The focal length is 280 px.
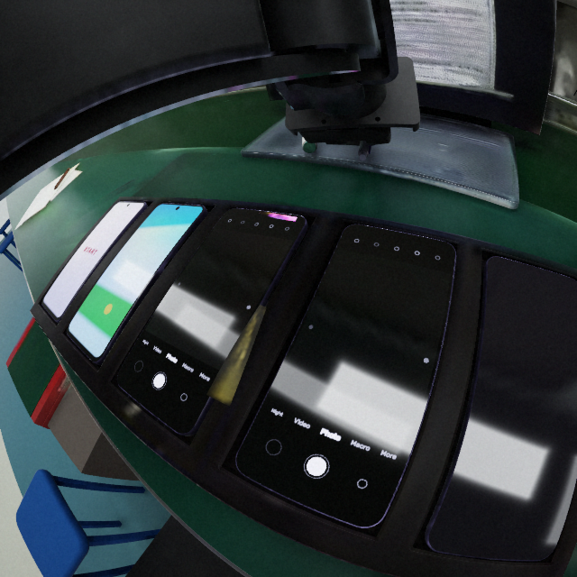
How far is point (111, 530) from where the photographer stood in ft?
2.181

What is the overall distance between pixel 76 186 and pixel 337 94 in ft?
2.253

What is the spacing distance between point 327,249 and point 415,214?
8.8 centimetres

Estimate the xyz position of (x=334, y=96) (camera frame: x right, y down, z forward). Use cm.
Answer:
(2.7, -11.1, 13.7)

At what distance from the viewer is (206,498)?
123 millimetres

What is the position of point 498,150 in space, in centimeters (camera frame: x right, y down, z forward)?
(23.2, -15.3, 22.8)

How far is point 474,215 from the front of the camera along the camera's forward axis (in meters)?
0.193

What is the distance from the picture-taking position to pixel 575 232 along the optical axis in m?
0.155

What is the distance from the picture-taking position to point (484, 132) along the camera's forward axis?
254 mm

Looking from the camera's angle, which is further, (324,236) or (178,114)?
(178,114)

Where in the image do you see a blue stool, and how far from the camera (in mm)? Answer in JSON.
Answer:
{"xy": [50, 504], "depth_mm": 362}

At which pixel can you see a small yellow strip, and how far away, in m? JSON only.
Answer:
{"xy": [224, 392], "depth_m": 0.139}

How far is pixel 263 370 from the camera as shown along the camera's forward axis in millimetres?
143

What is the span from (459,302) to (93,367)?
246 millimetres

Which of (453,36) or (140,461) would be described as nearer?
(140,461)

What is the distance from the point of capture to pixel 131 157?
1.608ft

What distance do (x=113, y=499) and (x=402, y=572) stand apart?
123.1 cm

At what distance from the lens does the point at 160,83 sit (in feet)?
0.153

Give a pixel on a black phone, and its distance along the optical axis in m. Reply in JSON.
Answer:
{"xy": [325, 407], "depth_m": 0.123}

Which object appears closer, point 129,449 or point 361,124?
point 129,449
